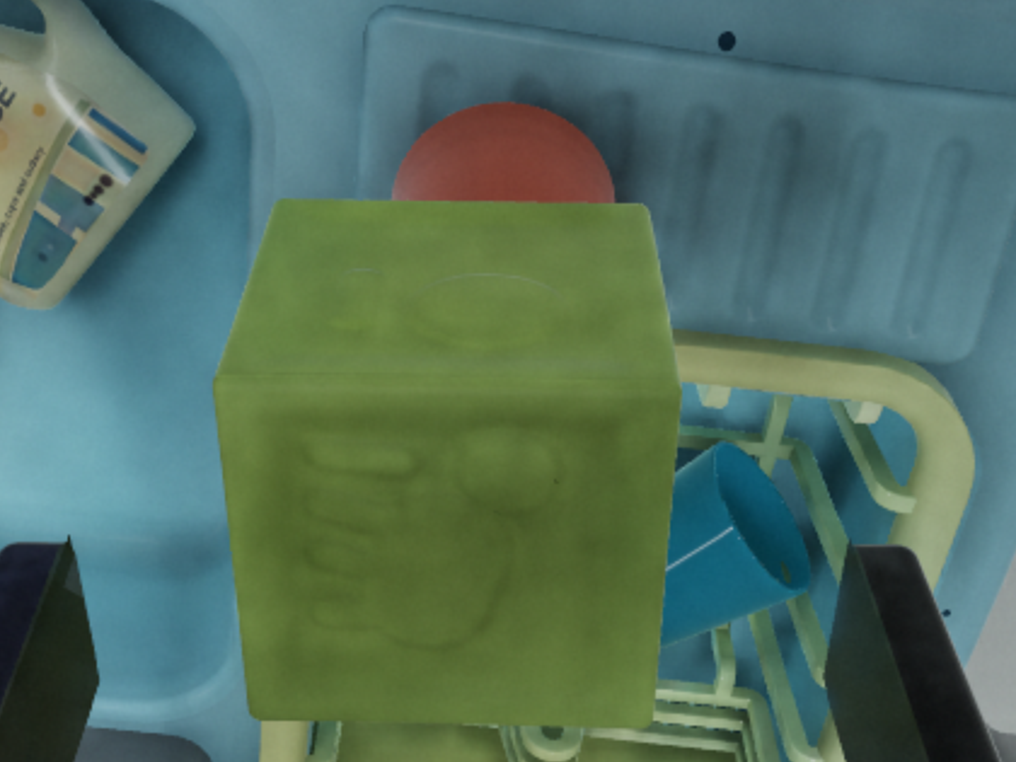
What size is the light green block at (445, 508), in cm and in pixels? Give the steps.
Physical size ≈ 7.2 cm
Edge pixels: (441, 722), (451, 201)
Apparent size = √((451 - 441)² + (722 - 201)²) = 521 px
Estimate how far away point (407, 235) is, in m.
0.198
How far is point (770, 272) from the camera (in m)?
0.273
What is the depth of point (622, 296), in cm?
18.2
